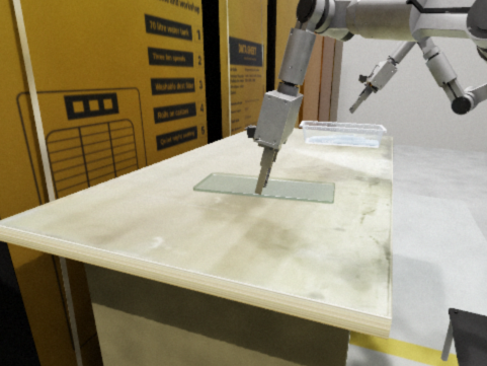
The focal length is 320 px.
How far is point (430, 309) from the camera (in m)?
1.462
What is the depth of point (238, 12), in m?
1.364
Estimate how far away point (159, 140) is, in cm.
93.7
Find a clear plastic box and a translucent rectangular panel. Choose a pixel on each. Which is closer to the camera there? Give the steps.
Clear plastic box: at (352, 133), depth ≈ 108.9 cm
Translucent rectangular panel: at (305, 193), depth ≈ 65.7 cm
Depths: 65.7 < 108.9
Answer: translucent rectangular panel
